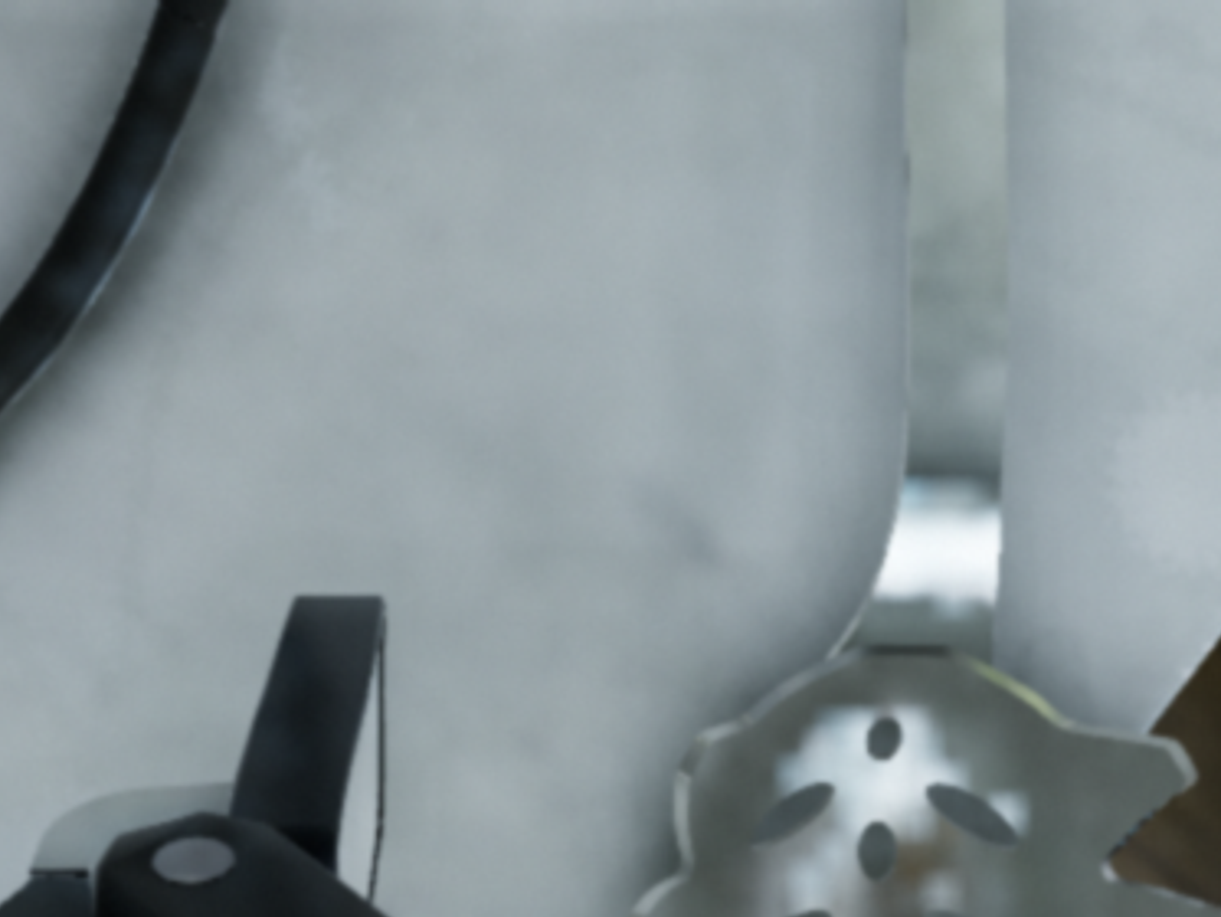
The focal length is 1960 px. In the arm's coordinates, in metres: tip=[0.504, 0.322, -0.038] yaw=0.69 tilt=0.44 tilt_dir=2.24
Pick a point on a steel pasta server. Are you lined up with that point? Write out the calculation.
Steel pasta server: pixel (1013, 767)
Where the gripper would land: (800, 648)
Gap right in the picture ~ 0.022 m
Gap up in the picture ~ -0.011 m
Picture right, in the arm's axes = (cos(yaw), sin(yaw)) = (cos(0.69), sin(0.69)) = (0.771, 0.637)
Picture up, in the arm's axes = (-sin(yaw), cos(yaw)) = (-0.637, 0.771)
Move = gap right * picture right + gap up * picture up = 0.022 * (0.771, 0.637) + (-0.011) * (-0.637, 0.771) = (0.024, 0.006) m
New position = tip + move = (0.504, 0.322) + (0.024, 0.006) = (0.528, 0.328) m
Distance to move = sqrt(0.024**2 + 0.006**2) = 0.025 m
Lined up (within 0.02 m)? 0.025 >= 0.02, so no
